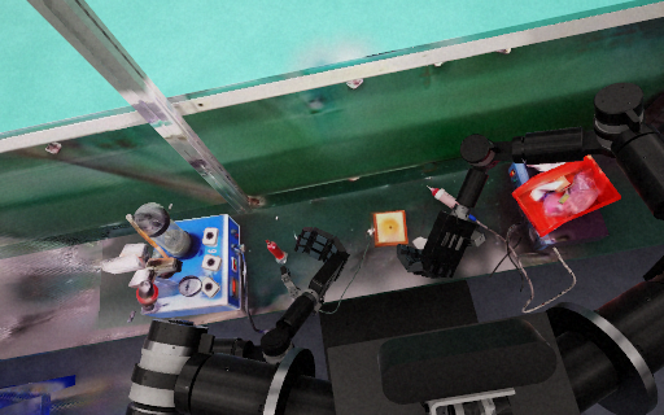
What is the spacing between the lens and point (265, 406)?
0.536 metres

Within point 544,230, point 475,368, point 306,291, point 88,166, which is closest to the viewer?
point 475,368

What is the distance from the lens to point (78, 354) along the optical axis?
1.994m

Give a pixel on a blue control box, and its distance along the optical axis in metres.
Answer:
(177, 261), 0.985 metres

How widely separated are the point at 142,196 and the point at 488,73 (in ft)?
4.069

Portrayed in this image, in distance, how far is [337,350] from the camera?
53.7 cm

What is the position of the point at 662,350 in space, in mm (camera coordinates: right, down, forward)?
(437, 190, 542)

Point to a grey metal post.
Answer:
(68, 14)

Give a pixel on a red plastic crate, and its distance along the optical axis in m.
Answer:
(534, 209), 1.129 m

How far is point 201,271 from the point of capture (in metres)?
1.124

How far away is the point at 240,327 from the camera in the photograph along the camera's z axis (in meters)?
1.947

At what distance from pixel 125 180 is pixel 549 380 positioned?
136.7 cm

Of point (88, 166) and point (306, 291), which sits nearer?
point (306, 291)

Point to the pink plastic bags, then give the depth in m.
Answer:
[579, 196], 1.099 m

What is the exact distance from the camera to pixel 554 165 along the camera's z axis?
3.758ft

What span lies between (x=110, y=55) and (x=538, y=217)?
1.063 metres

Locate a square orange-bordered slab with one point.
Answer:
[391,223]

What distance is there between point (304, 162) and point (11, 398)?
1.529 meters

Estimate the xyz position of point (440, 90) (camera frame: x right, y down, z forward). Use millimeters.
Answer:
(366, -397, 1385)

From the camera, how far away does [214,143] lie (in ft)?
4.650

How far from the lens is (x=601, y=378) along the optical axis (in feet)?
1.743

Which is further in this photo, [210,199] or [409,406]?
[210,199]
